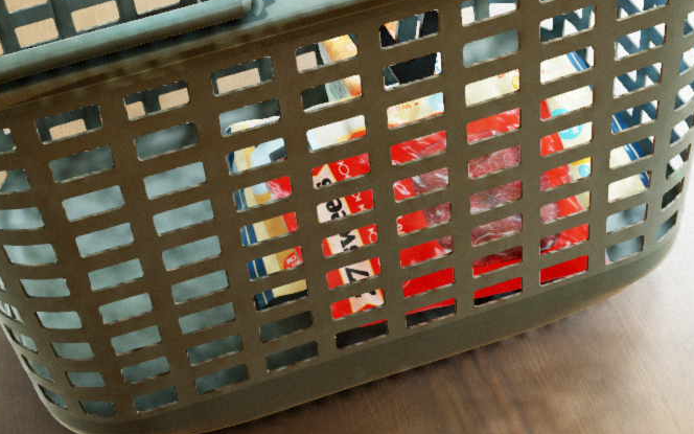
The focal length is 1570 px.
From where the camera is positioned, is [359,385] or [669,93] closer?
[669,93]

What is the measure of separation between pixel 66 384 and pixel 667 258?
0.336m

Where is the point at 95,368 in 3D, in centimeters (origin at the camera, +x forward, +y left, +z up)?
(72.7, 11.7, -7.0)

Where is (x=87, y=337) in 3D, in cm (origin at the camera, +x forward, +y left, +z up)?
(71.0, 11.8, -5.4)

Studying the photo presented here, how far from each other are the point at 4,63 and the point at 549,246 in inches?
12.73

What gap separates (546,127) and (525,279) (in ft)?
0.330

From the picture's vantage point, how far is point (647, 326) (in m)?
0.824

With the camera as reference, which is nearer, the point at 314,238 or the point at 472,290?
the point at 314,238

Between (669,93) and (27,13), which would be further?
(27,13)

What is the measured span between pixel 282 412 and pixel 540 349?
0.456 feet

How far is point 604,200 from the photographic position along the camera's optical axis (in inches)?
29.89

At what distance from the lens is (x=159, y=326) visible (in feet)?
2.354

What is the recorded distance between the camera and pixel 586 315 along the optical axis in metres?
0.835

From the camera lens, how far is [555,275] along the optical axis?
2.631 ft

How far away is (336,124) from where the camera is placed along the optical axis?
34.32 inches

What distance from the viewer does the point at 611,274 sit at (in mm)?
802

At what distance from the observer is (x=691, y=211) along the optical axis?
0.887 m
